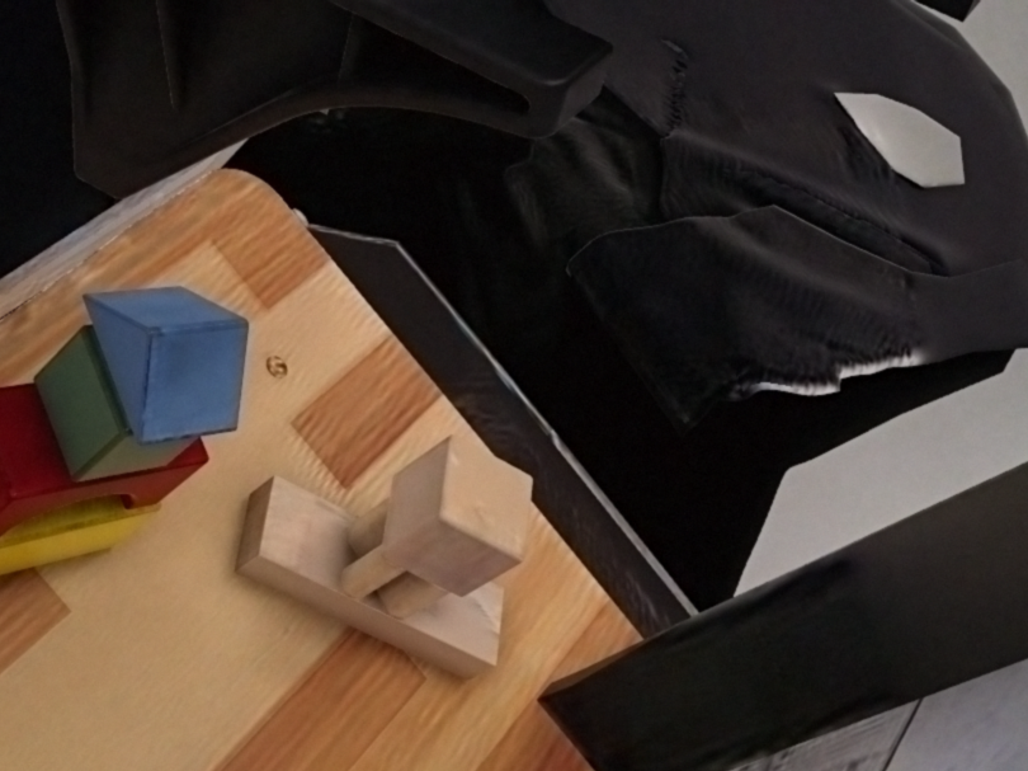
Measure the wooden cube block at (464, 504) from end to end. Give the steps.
Actual size ≈ 4.1 cm
Edge pixels: (427, 580), (490, 453)
Size in pixels = √((490 − 427)² + (580 − 453)²) = 142 px
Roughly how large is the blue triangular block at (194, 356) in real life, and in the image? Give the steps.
Actual size ≈ 3.3 cm
Edge pixels: (109, 370), (245, 349)
Size in pixels = √((245 − 109)² + (370 − 349)²) = 138 px
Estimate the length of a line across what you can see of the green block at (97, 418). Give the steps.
Actual size ≈ 3.6 cm
Edge pixels: (45, 363), (145, 469)
Size in pixels = √((145 − 45)² + (469 − 363)²) = 146 px
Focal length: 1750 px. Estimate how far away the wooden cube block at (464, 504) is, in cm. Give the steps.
Distance from the camera = focal length × actual size / size in pixels = 1750 × 4.1 / 142 = 50.5 cm
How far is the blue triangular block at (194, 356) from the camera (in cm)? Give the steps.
Distance from the camera = focal length × actual size / size in pixels = 1750 × 3.3 / 138 = 41.8 cm
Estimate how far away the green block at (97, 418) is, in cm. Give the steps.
Distance from the camera = focal length × actual size / size in pixels = 1750 × 3.6 / 146 = 43.2 cm
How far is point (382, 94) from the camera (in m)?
0.28
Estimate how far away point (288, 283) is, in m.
0.58
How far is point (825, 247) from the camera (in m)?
0.76
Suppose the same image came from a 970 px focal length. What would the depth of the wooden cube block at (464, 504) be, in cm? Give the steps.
Distance from the camera = focal length × actual size / size in pixels = 970 × 4.1 / 142 = 28.0 cm
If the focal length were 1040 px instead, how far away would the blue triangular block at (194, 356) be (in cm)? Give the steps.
Distance from the camera = focal length × actual size / size in pixels = 1040 × 3.3 / 138 = 24.9 cm
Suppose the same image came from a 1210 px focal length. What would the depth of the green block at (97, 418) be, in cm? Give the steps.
Distance from the camera = focal length × actual size / size in pixels = 1210 × 3.6 / 146 = 29.8 cm
